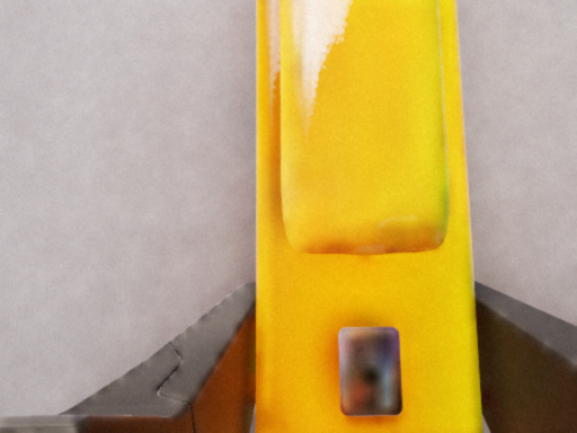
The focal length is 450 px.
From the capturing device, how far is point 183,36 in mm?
152

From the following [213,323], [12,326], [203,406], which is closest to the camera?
[203,406]

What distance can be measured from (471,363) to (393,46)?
0.201 feet

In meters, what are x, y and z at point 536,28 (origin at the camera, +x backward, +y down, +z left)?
(-0.149, -0.063, -0.083)

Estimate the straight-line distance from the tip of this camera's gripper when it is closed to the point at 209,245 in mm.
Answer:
54

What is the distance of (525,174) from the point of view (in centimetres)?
14.3

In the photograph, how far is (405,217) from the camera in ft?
0.270

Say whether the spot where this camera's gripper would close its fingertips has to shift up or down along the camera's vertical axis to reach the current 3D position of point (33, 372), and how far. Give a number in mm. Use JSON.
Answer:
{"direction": "down", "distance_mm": 28}

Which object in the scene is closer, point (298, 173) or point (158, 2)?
point (298, 173)

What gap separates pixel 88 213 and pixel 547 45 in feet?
0.527

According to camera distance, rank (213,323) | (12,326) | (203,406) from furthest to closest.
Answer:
(12,326), (213,323), (203,406)

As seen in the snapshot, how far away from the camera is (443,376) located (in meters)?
0.082

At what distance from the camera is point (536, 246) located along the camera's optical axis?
0.140 metres

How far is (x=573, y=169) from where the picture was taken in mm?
143

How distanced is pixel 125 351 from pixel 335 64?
108 mm

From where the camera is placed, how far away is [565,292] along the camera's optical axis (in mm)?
138

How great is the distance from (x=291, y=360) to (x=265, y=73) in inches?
2.24

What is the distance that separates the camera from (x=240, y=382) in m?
0.081

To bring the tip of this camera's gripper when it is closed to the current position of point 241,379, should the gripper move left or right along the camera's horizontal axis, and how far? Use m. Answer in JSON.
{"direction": "left", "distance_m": 0.023}

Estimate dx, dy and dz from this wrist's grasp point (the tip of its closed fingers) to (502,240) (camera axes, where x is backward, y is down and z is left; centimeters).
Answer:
(-3.1, -1.3, -5.2)

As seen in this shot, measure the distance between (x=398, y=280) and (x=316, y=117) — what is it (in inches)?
1.35

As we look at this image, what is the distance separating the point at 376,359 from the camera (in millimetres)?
79

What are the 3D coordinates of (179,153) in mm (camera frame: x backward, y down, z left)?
(-147, -21, 36)

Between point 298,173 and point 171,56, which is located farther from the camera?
point 171,56

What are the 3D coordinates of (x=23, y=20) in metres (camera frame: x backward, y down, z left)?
(-0.155, -0.068, 0.092)

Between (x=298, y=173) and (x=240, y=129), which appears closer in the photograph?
(x=298, y=173)

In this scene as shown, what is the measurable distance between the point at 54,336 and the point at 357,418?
0.105 metres
